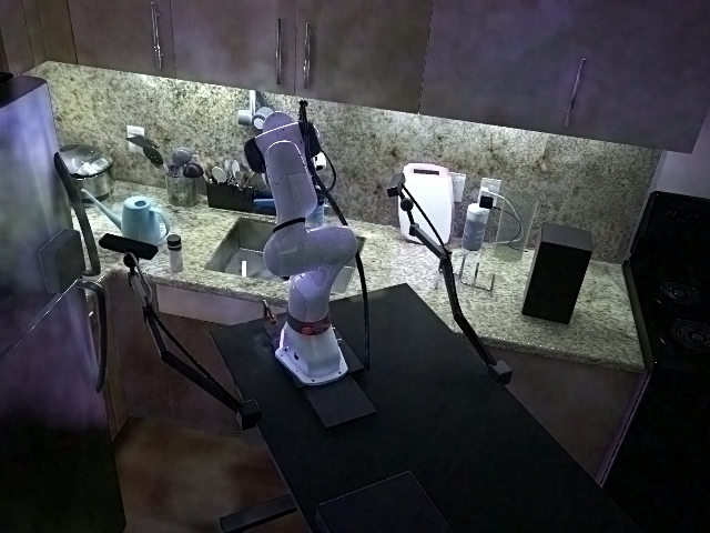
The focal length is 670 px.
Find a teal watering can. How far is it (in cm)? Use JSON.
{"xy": [138, 223], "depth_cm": 238.2}
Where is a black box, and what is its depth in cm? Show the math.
Position in the image: (553, 285)
Endpoints: (545, 319), (570, 226)
Span in the image = sqrt((570 - 545)^2 + (319 - 226)^2) = 96 px
Real span: about 32.2 cm
Depth = focal length * real span / span in the image = 670 * 32.2 / 96 = 224.7 cm
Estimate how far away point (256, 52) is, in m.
2.142
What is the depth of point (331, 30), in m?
2.056
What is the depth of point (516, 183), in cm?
251.8
